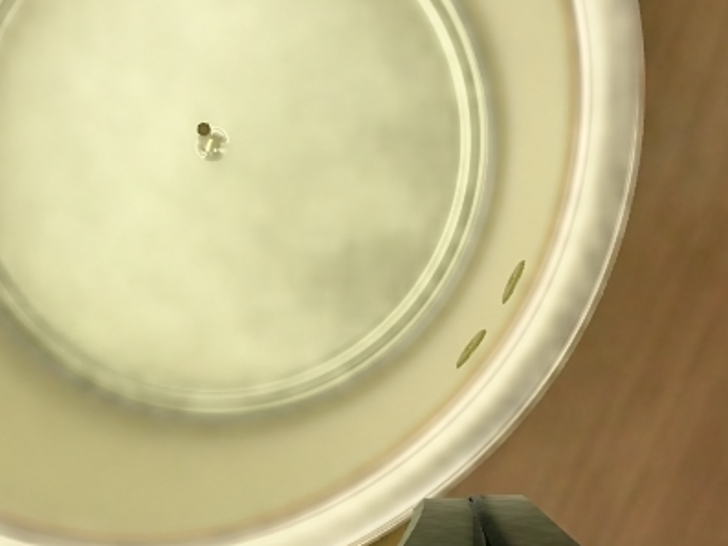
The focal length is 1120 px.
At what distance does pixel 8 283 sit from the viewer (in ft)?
0.83

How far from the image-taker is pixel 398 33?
0.807 ft

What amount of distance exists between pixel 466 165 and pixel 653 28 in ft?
0.17

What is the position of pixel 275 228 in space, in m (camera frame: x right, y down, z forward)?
(-0.019, -0.010, 0.249)

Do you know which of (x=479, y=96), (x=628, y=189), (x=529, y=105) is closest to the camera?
(x=628, y=189)

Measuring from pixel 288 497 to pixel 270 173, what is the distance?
87mm

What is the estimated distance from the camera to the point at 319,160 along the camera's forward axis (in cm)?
24.8

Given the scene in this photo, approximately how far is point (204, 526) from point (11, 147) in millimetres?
111

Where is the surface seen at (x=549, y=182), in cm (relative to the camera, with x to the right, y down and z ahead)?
(3.1, -1.5, 18.9)

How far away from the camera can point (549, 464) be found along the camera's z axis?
9.66 inches

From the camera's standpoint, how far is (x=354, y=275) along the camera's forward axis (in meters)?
0.25

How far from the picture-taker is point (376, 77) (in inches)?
9.71

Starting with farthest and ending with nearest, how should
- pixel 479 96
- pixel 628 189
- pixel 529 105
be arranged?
pixel 479 96 → pixel 529 105 → pixel 628 189

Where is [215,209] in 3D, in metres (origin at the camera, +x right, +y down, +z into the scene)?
(-0.033, -0.014, 0.250)

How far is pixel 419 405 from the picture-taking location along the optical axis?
194 millimetres

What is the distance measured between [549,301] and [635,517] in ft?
0.29

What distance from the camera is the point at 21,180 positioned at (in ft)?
0.83

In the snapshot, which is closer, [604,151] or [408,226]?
[604,151]

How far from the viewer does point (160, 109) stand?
25.1 centimetres

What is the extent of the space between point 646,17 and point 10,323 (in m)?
0.16

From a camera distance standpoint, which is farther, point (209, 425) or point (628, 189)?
point (209, 425)

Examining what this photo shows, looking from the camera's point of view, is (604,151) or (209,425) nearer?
(604,151)

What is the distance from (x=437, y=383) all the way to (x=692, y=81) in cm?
9.6
